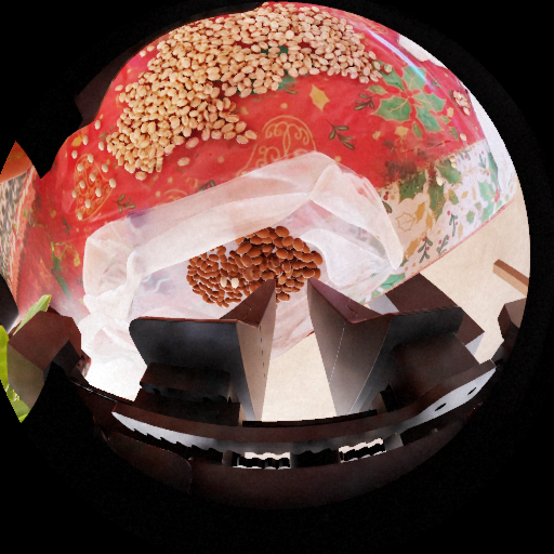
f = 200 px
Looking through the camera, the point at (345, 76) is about 4 inches away.
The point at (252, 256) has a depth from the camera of 6 inches.
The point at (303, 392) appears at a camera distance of 60 inches.
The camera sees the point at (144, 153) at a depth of 4 inches.
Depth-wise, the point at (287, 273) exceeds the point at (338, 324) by 4 inches.
